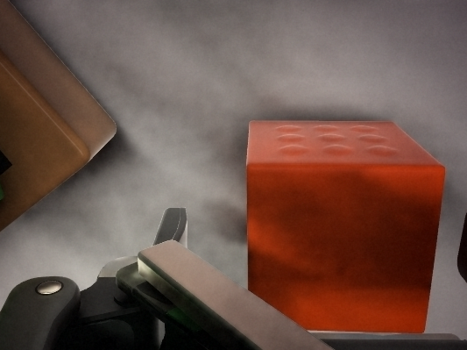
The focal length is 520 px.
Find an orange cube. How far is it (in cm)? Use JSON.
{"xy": [322, 203], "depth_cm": 14.3}
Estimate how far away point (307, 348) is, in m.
0.080
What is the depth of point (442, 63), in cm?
18.3
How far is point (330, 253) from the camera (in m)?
0.148
